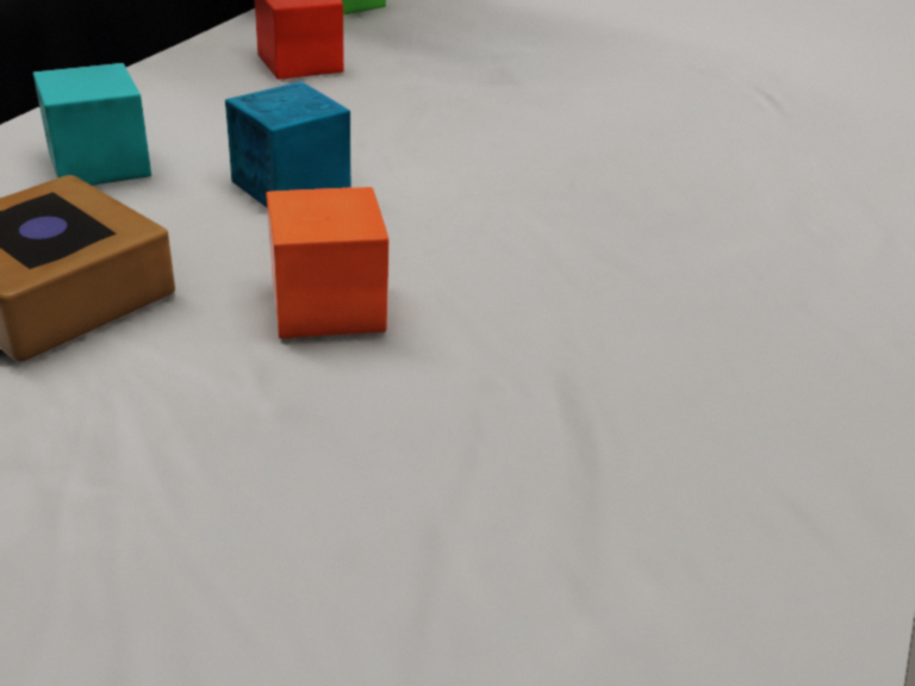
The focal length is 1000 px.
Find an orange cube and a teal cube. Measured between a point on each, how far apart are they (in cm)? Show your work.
Orange cube: pixel (315, 244), depth ≈ 46.2 cm
Teal cube: pixel (104, 122), depth ≈ 58.9 cm
Gap in the image plane ≈ 16.6 cm
Depth gap = 58.9 - 46.2 = 12.7 cm
Straight-line distance = √(gap in the image plane² + depth gap²) = √(16.6² + 12.7²) = 20.9 cm
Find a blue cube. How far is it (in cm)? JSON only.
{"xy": [279, 153], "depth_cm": 56.7}
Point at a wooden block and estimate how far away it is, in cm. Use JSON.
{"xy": [60, 234], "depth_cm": 48.6}
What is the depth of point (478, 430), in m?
0.445
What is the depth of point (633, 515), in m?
0.408
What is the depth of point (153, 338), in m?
0.486
